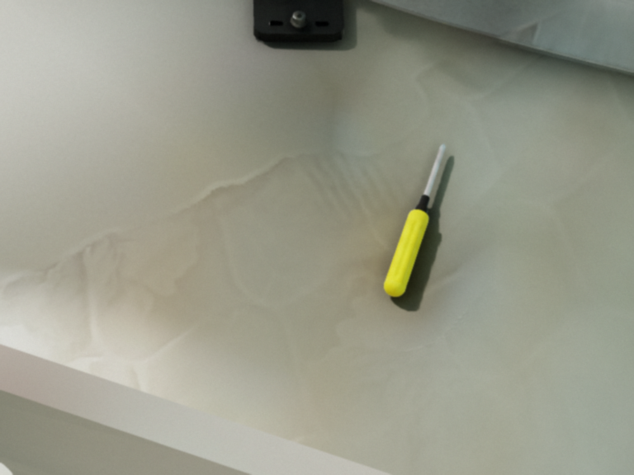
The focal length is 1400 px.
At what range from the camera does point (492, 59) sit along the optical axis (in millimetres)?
1070

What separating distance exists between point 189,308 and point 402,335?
143 millimetres

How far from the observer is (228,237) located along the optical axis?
0.967 meters

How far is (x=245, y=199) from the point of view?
38.83 inches

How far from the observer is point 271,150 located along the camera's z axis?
39.87 inches

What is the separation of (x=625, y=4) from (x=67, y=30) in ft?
1.417

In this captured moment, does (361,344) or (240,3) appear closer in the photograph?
(361,344)

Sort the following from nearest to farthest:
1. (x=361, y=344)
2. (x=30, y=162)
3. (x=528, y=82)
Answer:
(x=361, y=344) → (x=30, y=162) → (x=528, y=82)

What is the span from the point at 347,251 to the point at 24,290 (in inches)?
8.67

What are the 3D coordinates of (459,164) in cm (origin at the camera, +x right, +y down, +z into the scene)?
(10.3, -5.3, 101.5)

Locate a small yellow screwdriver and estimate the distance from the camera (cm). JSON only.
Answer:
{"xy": [419, 213], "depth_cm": 97.1}

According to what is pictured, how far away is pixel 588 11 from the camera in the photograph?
1.089 m

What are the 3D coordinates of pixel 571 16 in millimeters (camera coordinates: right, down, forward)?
(198, -172, 1088)

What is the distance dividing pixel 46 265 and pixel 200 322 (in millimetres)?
113

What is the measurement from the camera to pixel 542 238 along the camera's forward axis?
979 mm

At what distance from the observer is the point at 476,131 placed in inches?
40.62

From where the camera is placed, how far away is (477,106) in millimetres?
1045

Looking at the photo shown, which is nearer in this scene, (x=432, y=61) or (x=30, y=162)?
(x=30, y=162)
